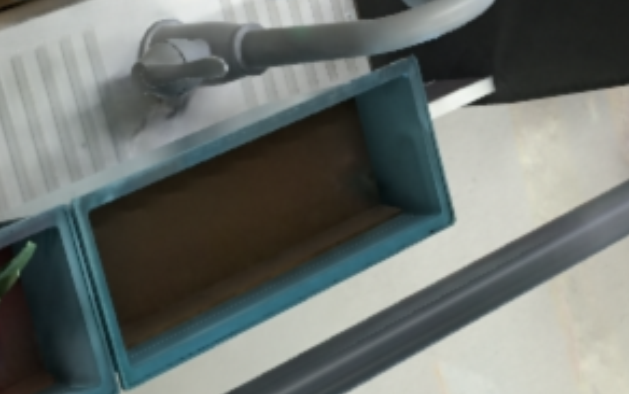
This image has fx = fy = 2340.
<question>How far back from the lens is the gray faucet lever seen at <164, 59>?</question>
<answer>1.33m</answer>
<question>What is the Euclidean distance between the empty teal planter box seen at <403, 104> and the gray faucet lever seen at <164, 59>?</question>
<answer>0.14m</answer>
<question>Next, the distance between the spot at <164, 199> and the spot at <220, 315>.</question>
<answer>0.07m</answer>
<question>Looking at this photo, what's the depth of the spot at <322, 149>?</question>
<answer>1.32m</answer>
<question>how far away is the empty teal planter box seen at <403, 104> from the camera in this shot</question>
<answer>1.32m</answer>
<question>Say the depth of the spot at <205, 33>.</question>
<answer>1.36m</answer>
